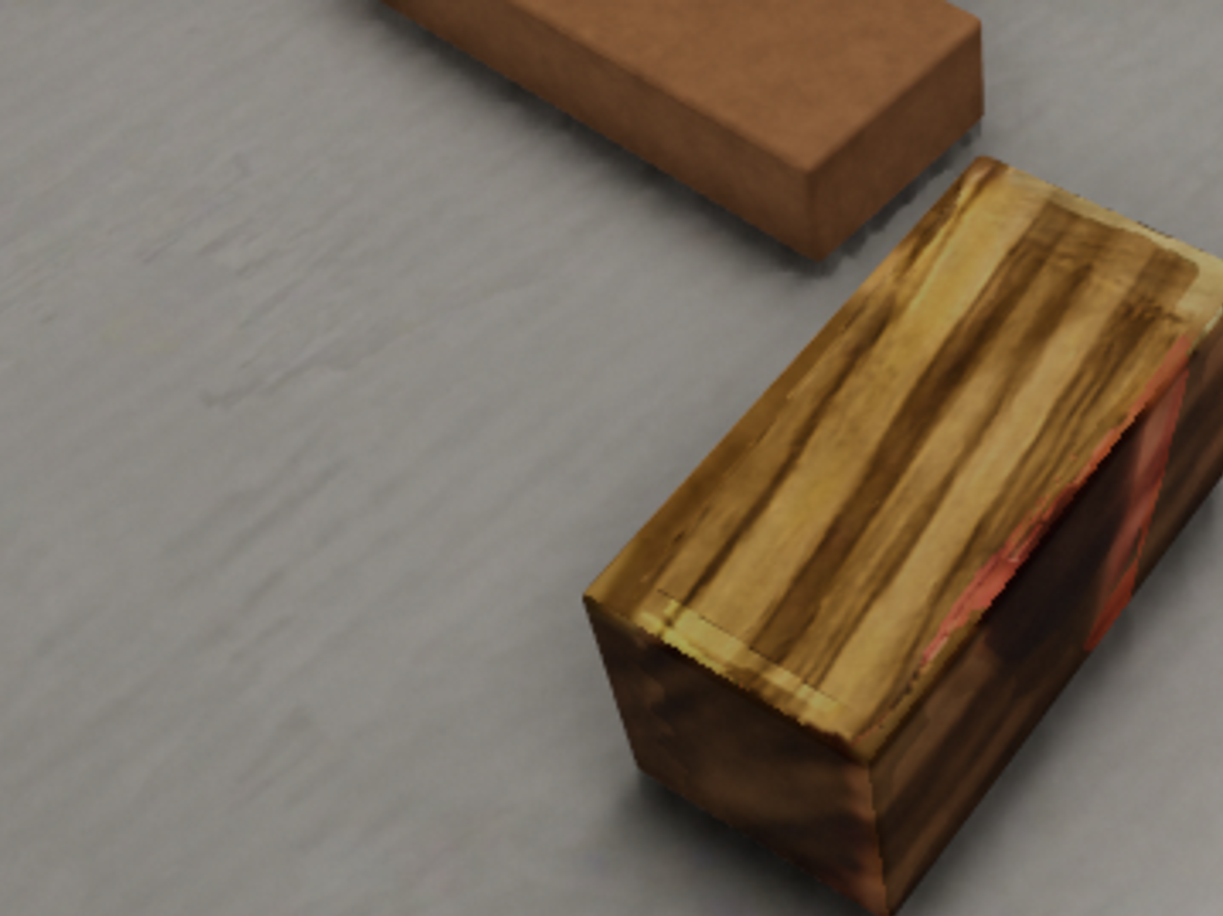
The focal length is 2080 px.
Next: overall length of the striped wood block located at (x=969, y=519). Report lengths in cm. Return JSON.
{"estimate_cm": 6.5}
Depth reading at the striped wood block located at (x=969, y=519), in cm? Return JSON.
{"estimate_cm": 16.9}
